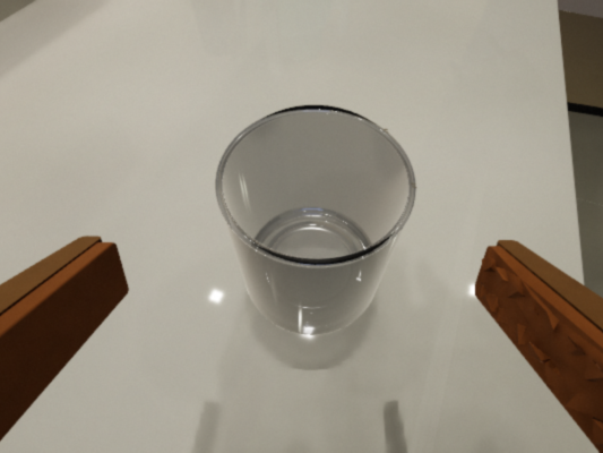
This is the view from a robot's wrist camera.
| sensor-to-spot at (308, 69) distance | 29 cm |
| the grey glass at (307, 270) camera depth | 9 cm |
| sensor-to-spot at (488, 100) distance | 26 cm |
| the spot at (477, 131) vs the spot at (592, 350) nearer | the spot at (592, 350) |
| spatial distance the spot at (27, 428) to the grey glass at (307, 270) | 16 cm |
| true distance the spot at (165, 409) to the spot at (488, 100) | 32 cm |
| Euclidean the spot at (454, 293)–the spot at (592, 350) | 15 cm |
